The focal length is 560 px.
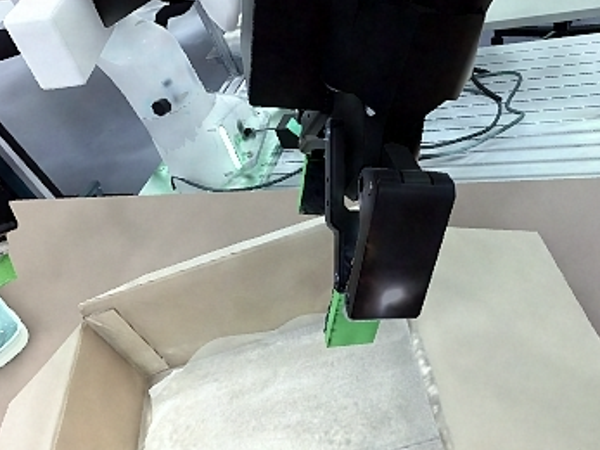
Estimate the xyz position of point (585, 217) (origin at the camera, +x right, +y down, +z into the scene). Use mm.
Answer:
(259, -7, 480)

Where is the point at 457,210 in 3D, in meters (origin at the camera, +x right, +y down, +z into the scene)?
(0.158, -0.014, 0.544)

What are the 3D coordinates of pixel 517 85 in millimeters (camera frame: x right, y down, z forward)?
(356, -225, 889)

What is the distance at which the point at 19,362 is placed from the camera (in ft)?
2.006

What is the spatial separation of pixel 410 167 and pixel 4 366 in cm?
57.0

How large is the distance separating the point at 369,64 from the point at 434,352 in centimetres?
20.1

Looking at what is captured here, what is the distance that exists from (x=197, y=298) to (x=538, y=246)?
276mm

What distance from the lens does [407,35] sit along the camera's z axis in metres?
0.176

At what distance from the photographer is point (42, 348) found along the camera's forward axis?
0.615m

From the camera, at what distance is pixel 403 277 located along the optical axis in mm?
193

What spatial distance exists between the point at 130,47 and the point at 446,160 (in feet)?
1.561

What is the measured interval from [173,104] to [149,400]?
508 millimetres

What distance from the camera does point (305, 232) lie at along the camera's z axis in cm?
43.0

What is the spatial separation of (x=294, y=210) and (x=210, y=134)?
1.136ft

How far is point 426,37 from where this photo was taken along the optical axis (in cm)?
17.7

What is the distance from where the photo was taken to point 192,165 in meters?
0.948

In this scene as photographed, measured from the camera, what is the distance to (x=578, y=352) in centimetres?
34.2

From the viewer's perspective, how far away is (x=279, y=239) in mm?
433

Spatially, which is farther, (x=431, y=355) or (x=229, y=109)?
(x=229, y=109)
